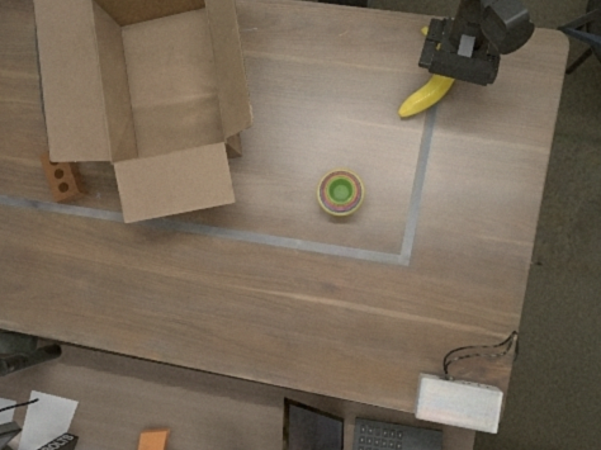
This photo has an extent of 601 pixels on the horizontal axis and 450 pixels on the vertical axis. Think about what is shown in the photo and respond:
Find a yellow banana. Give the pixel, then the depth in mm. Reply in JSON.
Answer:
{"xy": [432, 91], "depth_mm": 1080}

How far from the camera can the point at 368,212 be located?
43.79 inches

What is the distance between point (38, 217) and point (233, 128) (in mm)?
489

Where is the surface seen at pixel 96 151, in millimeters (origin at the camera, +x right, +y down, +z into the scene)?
(-352, -127, 1015)

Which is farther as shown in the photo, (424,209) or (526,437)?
(526,437)

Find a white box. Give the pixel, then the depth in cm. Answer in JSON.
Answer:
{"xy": [471, 408], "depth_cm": 102.1}

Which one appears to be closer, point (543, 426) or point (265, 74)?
point (265, 74)

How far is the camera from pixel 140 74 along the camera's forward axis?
1.173 meters

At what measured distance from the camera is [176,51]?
1.168m

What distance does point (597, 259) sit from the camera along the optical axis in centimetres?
191.4

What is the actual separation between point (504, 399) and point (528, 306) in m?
0.941

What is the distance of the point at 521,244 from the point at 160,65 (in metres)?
0.767

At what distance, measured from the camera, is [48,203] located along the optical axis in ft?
3.881

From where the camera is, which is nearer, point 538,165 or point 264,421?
point 538,165

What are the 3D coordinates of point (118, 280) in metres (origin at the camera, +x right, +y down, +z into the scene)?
(-0.360, 0.110, 1.156)

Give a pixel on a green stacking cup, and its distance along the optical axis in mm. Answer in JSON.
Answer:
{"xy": [341, 185], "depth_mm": 1072}

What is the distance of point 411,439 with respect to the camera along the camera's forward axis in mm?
1225

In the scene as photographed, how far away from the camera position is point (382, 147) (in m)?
1.118

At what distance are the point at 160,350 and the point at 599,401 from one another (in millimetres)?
1461

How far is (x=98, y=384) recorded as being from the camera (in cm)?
132.2

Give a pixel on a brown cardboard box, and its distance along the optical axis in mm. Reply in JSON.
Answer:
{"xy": [181, 62], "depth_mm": 1165}
